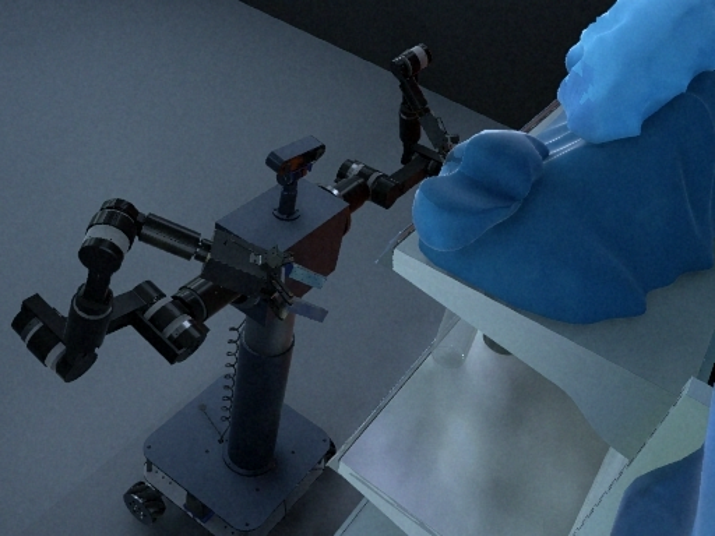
Say the depth of pixel (118, 487). In feet, please.
Answer:
8.1 ft.
Estimate how far pixel (214, 263) lies from pixel (108, 394) in the physical scene. In feet, please.
Answer:
6.3 ft.
Please estimate how far pixel (102, 222) lies from pixel (363, 395). In feet, please.
Answer:
6.9 ft.
Which of pixel (404, 83) or pixel (363, 395) is the shorter distance from the camera?
Answer:
Pixel (404, 83).
Order pixel (3, 420) and pixel (102, 222) by distance to the camera: which is closest?
Answer:
Pixel (102, 222).
